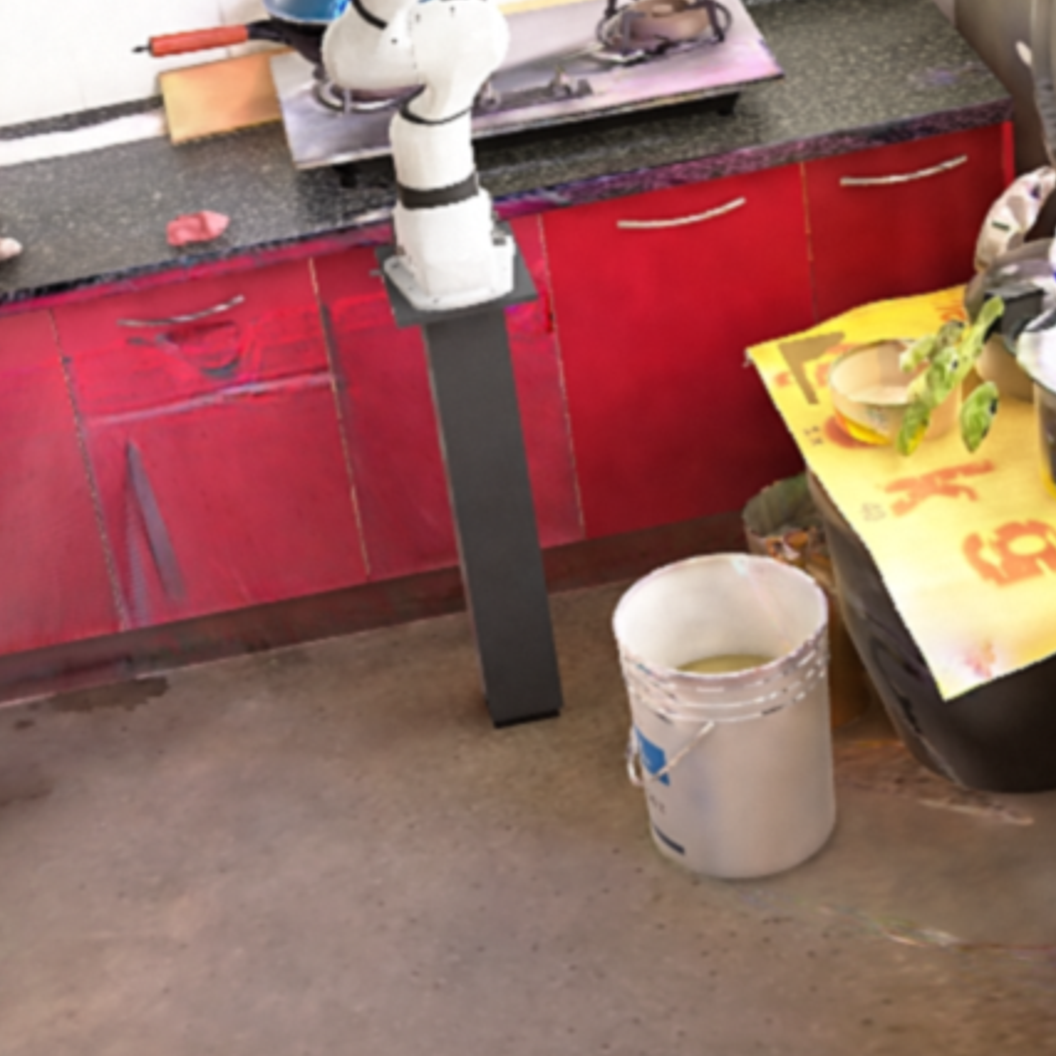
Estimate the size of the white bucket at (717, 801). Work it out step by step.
Real size ≈ 44.9 cm
Edge pixels: (717, 555), (732, 877)
Size in pixels = √((732 - 717)² + (877 - 555)²) = 322 px
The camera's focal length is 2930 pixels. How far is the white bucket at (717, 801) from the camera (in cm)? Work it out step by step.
Depth = focal length × real size / size in pixels = 2930 × 44.9 / 322 = 408.6 cm
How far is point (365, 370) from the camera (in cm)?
452.9
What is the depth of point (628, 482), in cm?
467.6
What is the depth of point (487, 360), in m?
4.165
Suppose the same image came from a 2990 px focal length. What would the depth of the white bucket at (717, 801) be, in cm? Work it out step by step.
Depth = focal length × real size / size in pixels = 2990 × 44.9 / 322 = 416.9 cm
